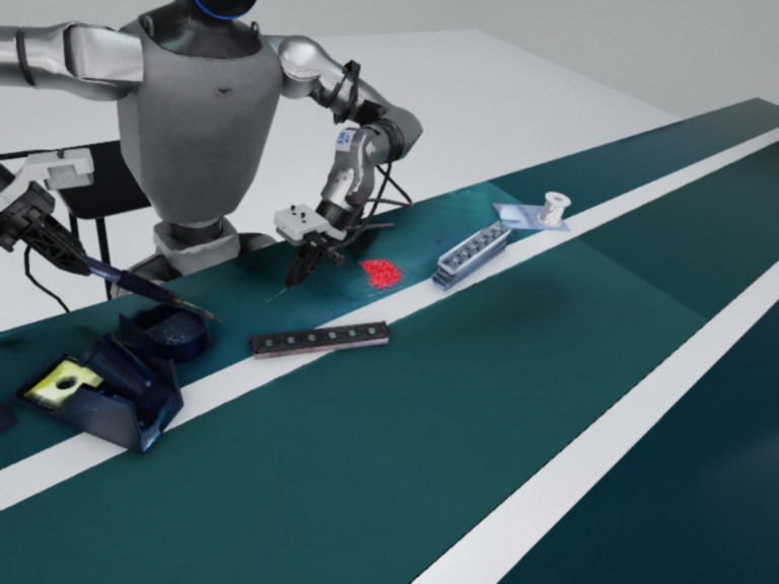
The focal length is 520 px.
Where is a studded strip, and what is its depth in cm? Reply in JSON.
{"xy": [341, 333], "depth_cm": 76.2}
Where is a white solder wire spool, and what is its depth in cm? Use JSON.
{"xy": [551, 216], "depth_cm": 110.9}
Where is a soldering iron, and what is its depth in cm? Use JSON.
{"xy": [161, 294], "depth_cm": 62.3}
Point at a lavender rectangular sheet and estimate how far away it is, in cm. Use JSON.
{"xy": [520, 213], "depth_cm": 114.4}
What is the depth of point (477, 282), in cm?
93.2
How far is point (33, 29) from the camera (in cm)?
59.1
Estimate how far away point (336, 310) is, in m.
0.814
